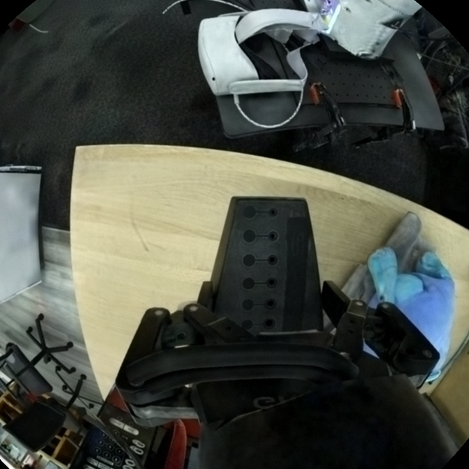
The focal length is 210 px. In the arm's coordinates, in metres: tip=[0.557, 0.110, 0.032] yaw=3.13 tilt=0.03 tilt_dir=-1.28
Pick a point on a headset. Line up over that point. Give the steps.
Headset: at (219, 60)
Spot straight below the gripper: (255, 253)
Error right in the image ≈ -0.047 m
Error up in the image ≈ 0.277 m
Image right, in the arm's axes = (cos(yaw), sin(yaw)) = (cos(3.13), sin(3.13)) = (-1.000, 0.012)
Image up, in the arm's axes = (-sin(yaw), cos(yaw)) = (-0.012, -1.000)
Move = error right × image right + error up × image up = -0.047 × (-1.000, 0.012) + 0.277 × (-0.012, -1.000) = (0.044, -0.278) m
Target = tip + move = (0.557, 0.110) + (0.044, -0.278) = (0.601, -0.168) m
Length of the move = √(0.044² + (-0.278)²) = 0.281 m
Lined up to begin with (within 0.02 m)? 0.281 ≥ 0.02, so no
